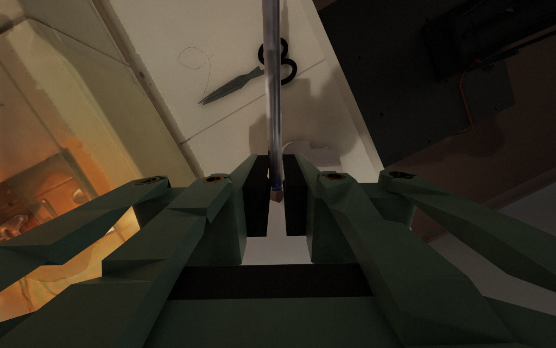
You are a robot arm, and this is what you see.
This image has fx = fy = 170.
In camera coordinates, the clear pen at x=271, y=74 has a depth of 8.2 cm.
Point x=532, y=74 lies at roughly 86.0 cm from the camera.
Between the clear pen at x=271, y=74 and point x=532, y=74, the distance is 160.8 cm.
